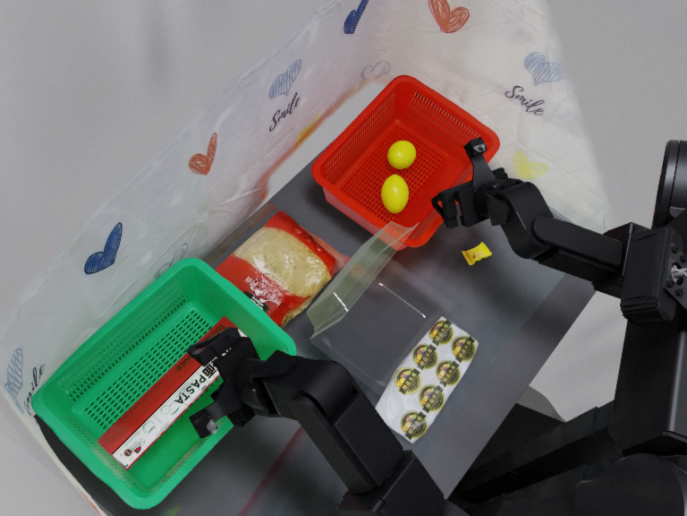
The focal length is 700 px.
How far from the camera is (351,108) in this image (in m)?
1.512

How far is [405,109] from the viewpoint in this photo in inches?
57.95

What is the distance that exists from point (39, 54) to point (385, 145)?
92.1 cm

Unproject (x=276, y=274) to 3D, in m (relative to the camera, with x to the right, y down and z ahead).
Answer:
(-0.120, 0.030, 1.257)

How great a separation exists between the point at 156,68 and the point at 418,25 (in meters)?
0.675

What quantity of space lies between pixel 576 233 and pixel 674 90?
290 millimetres

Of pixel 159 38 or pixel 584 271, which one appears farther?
pixel 584 271

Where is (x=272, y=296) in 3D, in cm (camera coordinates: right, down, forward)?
(-12.7, 6.8, 124.3)

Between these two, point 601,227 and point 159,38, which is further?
point 601,227

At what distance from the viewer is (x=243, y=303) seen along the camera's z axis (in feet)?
3.779

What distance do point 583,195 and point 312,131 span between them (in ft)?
1.831

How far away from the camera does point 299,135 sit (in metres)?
1.338

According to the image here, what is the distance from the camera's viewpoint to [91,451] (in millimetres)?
1014

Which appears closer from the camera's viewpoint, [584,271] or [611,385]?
[584,271]

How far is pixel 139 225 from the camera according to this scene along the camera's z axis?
0.985m

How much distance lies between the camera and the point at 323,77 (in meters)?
1.253

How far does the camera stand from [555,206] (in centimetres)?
146.4

